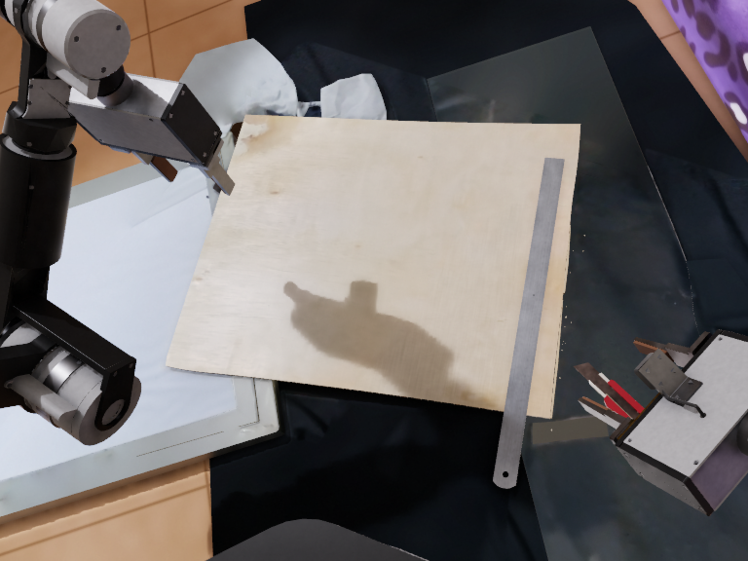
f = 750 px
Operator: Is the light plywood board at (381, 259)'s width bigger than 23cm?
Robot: Yes
